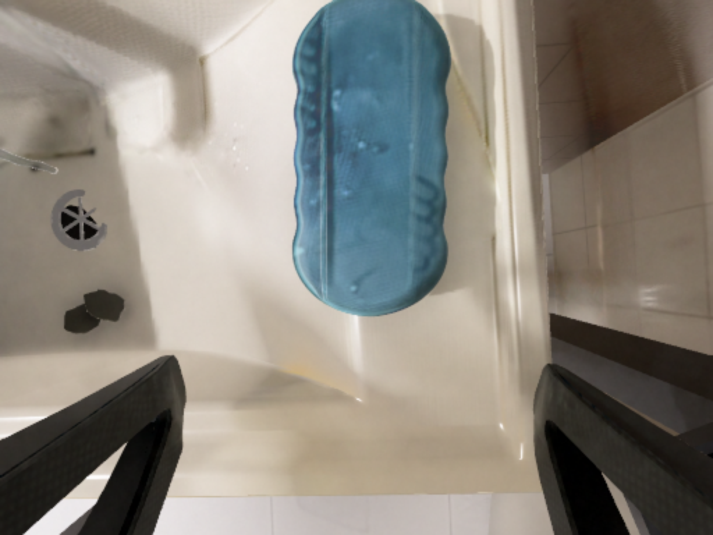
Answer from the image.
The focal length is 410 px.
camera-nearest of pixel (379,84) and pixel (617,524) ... pixel (617,524)
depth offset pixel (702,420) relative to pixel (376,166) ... 10 cm
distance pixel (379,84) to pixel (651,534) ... 23 cm
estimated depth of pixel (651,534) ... 18 cm
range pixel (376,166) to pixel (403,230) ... 3 cm
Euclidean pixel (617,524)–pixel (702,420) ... 25 cm
